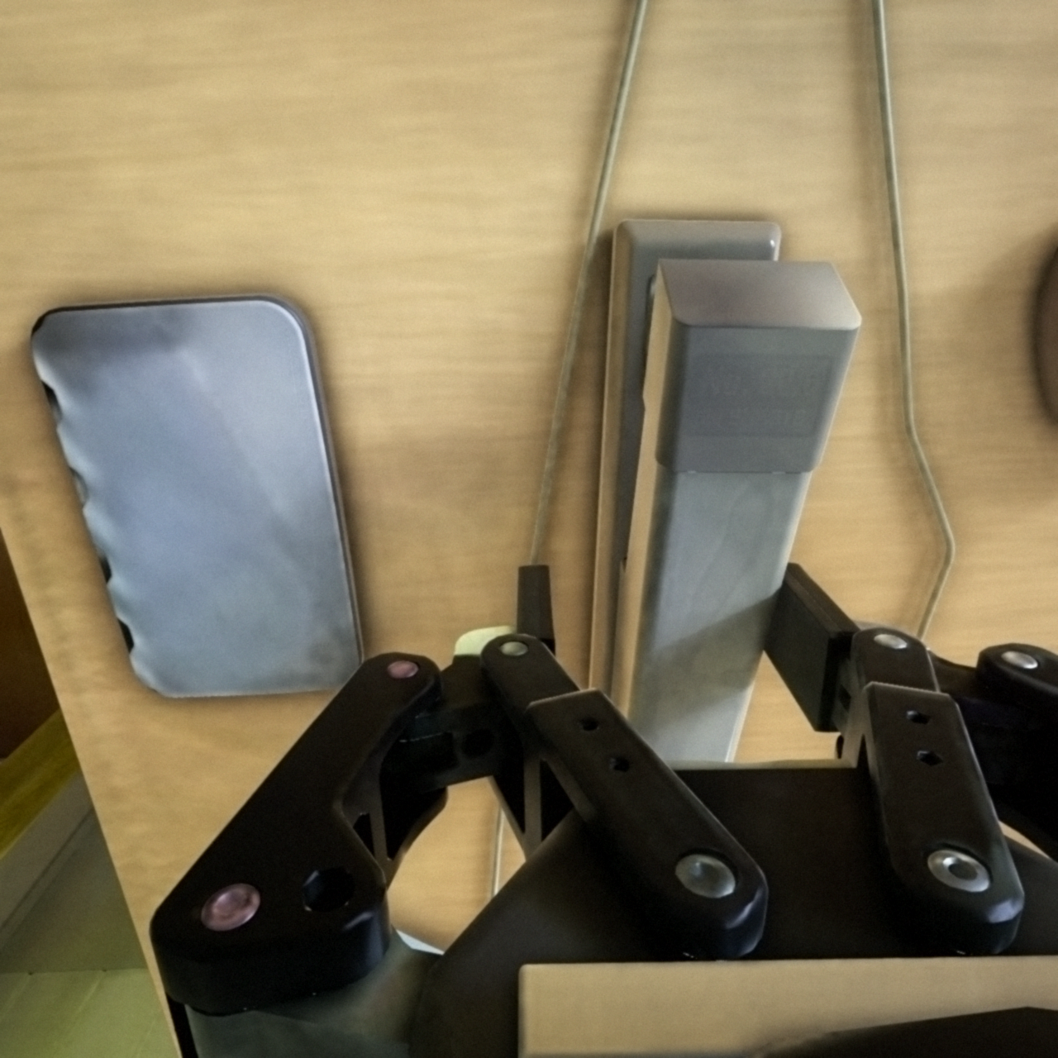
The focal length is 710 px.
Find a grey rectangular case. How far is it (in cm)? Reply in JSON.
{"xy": [145, 433], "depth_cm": 17.6}
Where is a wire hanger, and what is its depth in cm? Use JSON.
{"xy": [889, 154], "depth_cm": 16.3}
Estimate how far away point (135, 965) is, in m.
0.802
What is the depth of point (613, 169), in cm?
16.7
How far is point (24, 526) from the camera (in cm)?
19.7
